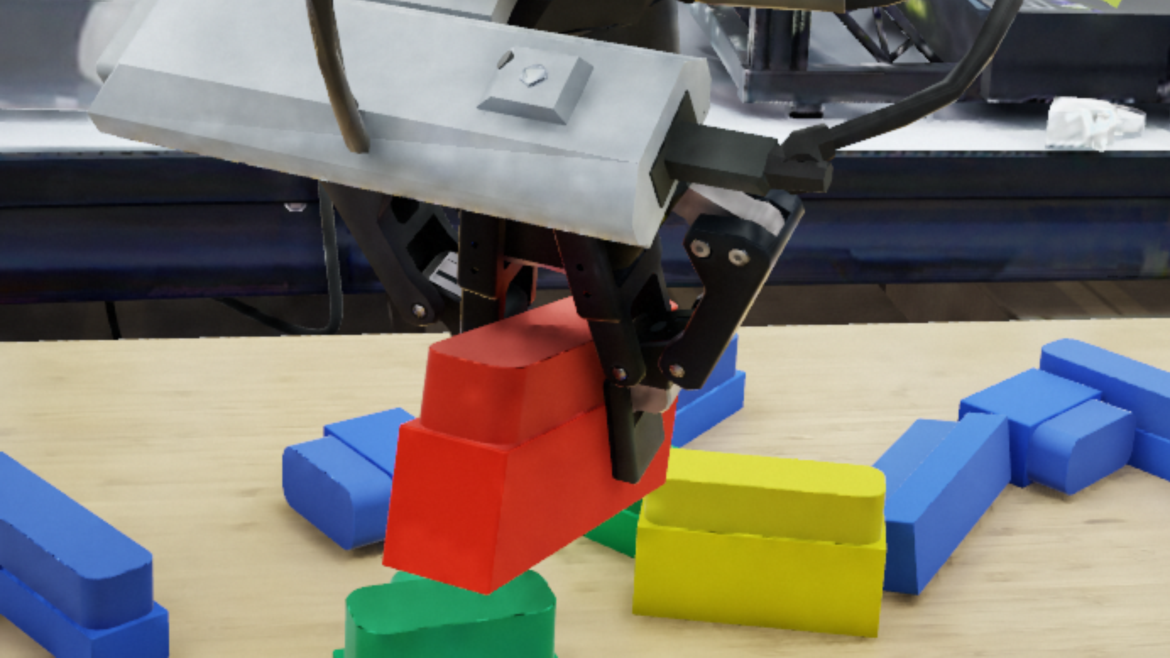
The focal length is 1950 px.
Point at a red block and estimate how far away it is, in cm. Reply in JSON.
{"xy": [514, 449], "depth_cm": 49.4}
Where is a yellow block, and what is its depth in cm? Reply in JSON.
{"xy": [812, 577], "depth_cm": 74.3}
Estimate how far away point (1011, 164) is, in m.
1.196
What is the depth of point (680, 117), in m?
0.395
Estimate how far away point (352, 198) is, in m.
0.540
